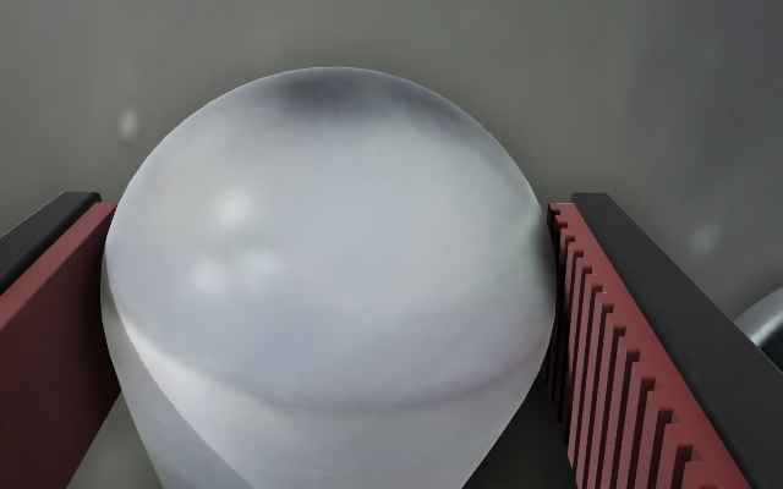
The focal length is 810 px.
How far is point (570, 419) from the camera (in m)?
0.086
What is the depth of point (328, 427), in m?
0.075
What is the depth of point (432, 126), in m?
0.083
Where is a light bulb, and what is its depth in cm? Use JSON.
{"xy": [337, 283], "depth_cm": 7.3}
